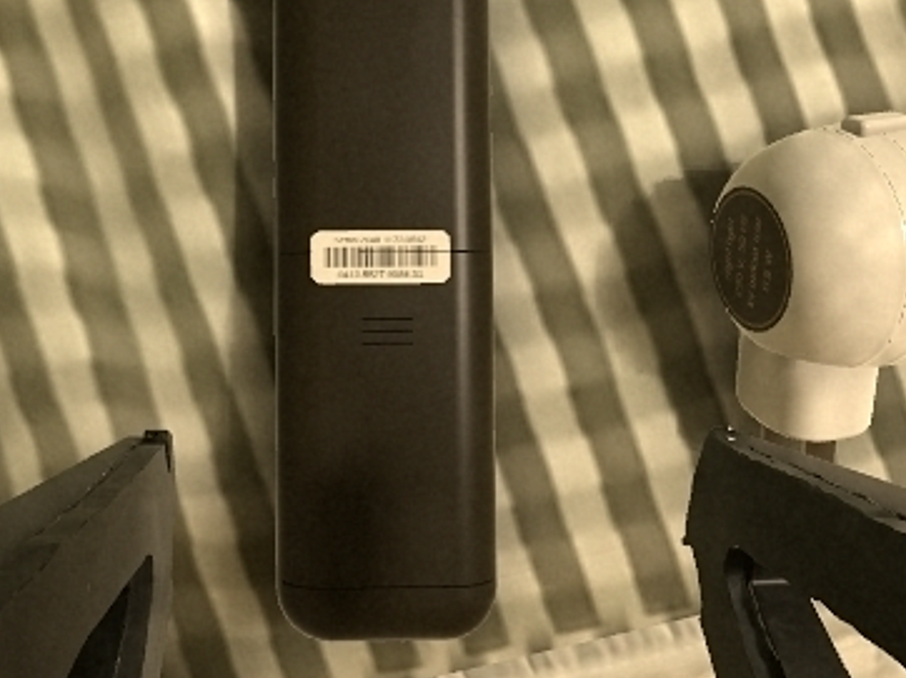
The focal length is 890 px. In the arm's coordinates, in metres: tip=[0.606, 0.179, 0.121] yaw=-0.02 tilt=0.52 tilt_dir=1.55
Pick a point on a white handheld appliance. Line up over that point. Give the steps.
White handheld appliance: pixel (824, 293)
Going straight down, the gripper lands at: (399, 432)
Gap right in the image ≈ 0.068 m
Gap up in the image ≈ 0.023 m
Image right, in the arm's axes = (cos(yaw), sin(yaw)) = (cos(-0.02), sin(-0.02)) = (1.000, -0.020)
Image up, in the arm's axes = (-sin(yaw), cos(yaw)) = (0.020, 1.000)
Move = gap right × image right + gap up × image up = 0.068 × (1.000, -0.020) + 0.023 × (0.020, 1.000) = (0.068, 0.022) m
Goal = tip + move = (0.606, 0.179) + (0.068, 0.022) = (0.674, 0.201) m
Length of the move = √(0.068² + 0.022²) = 0.071 m
Lined up to begin with (within 0.02 m)? 0.071 ≥ 0.02, so no
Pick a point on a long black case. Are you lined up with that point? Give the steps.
Long black case: pixel (379, 68)
Going straight down, the gripper lands at: (399, 432)
Gap right in the image ≈ -0.003 m
Gap up in the image ≈ 0.066 m
Image right, in the arm's axes = (cos(yaw), sin(yaw)) = (cos(-0.02), sin(-0.02)) = (1.000, -0.020)
Image up, in the arm's axes = (-sin(yaw), cos(yaw)) = (0.020, 1.000)
Move = gap right × image right + gap up × image up = -0.003 × (1.000, -0.020) + 0.066 × (0.020, 1.000) = (-0.002, 0.066) m
Goal = tip + move = (0.606, 0.179) + (-0.002, 0.066) = (0.604, 0.245) m
Length of the move = √((-0.002)² + 0.066²) = 0.066 m
Lined up (within 0.02 m)? 0.066 ≥ 0.02, so no
